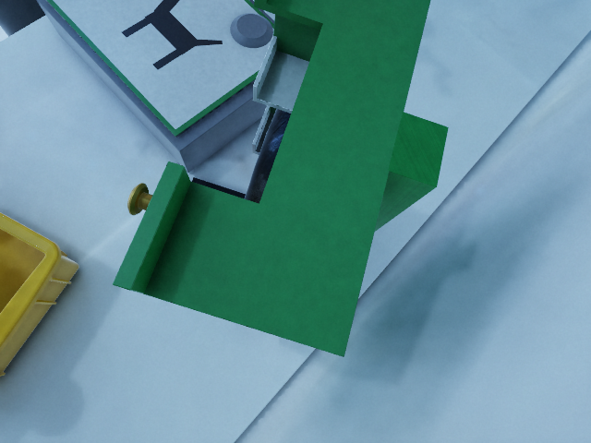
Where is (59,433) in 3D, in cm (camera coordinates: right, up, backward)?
(-22.2, -19.9, -33.7)

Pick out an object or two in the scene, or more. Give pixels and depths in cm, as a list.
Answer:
- green rack (343,101): 15.4 cm
- slab (216,122): 38.2 cm

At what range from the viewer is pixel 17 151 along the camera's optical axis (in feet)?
1.325

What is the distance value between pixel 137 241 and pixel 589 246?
169 mm

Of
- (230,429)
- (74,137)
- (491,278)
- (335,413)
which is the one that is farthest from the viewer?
(74,137)

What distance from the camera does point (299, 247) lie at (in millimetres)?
134

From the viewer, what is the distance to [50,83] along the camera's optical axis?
16.97 inches

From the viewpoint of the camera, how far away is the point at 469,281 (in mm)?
210

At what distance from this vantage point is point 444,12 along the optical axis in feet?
1.771

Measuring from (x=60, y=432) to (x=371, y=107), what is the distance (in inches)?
15.73

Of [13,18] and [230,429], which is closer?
[230,429]

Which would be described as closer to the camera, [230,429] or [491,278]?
[491,278]

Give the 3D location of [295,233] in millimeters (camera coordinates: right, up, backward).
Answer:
(0, -4, -136)

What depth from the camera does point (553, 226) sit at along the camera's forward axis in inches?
7.05

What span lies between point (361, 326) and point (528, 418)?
228 millimetres

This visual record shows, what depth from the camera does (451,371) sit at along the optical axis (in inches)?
6.00

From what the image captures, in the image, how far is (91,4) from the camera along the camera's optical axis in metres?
0.398
